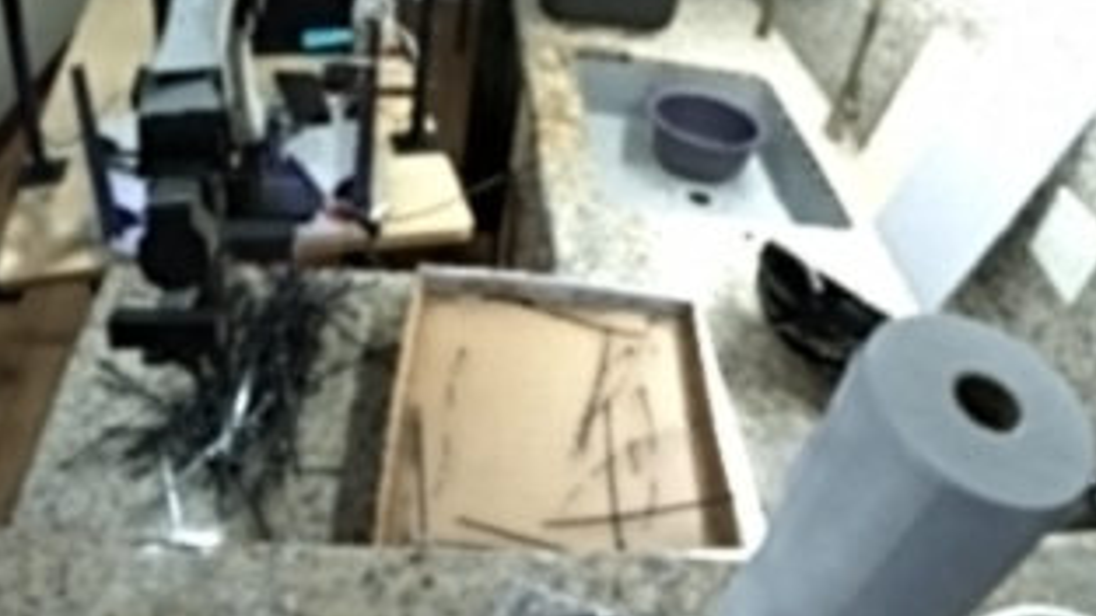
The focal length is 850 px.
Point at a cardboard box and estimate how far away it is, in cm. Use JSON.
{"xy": [551, 365], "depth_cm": 94.7}
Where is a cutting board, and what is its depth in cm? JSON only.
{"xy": [1038, 117], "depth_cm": 95.1}
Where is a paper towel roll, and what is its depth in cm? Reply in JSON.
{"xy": [877, 540], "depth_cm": 41.5}
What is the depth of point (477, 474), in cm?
82.8
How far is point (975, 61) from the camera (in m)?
1.097
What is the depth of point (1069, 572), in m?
0.712
